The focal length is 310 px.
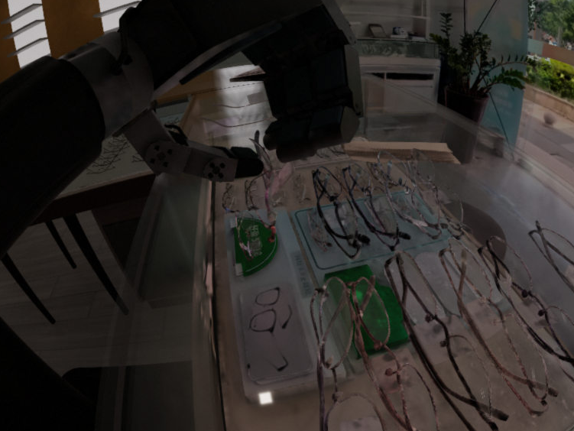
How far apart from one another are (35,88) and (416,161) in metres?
0.33

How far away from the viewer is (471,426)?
10.9cm

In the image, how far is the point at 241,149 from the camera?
253 millimetres

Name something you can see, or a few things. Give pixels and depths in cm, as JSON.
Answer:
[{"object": "black folded eyeglasses", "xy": [541, 312], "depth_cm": 14.3}, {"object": "dark folded eyeglasses", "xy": [456, 345], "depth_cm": 13.4}]

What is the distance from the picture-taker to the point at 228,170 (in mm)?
236

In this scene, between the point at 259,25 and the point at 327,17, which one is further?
the point at 327,17

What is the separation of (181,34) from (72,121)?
0.05 meters

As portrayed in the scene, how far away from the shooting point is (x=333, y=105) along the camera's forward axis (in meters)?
0.21

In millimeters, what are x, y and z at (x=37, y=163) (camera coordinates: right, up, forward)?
(-78, 17, 75)

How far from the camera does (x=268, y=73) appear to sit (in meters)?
0.27

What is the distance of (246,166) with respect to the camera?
248 mm

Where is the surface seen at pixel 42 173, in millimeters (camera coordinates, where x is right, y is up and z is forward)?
(-79, 14, 78)

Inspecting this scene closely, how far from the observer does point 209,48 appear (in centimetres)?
9.8

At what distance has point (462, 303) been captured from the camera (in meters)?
0.18

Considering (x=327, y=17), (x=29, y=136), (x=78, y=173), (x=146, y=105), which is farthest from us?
(x=327, y=17)

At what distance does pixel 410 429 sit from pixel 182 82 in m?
0.22

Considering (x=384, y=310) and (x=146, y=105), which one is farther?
(x=384, y=310)
